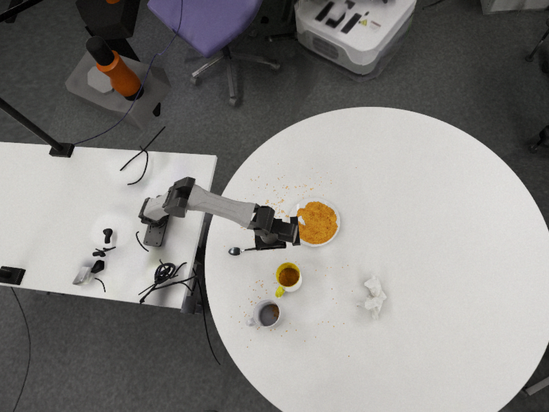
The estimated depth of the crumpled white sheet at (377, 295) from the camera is 1.21 m.
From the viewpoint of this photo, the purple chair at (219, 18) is 2.04 m away.
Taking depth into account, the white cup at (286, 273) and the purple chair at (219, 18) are 1.52 m apart.
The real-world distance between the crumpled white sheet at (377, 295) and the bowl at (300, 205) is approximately 0.42 m.
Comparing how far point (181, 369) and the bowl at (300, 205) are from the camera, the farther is point (181, 369).
